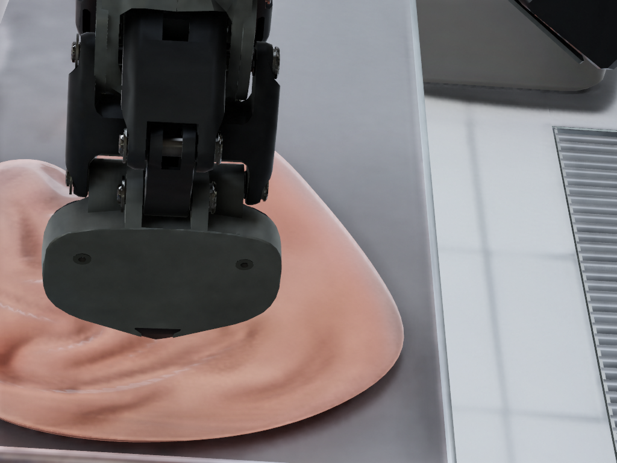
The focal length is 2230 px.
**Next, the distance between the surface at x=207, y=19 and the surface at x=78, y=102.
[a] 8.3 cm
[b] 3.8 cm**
[b] 3.8 cm

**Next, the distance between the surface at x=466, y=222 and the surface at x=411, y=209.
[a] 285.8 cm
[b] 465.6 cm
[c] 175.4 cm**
[c] 175.4 cm

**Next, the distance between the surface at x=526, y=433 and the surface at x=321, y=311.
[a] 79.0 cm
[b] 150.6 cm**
[b] 150.6 cm

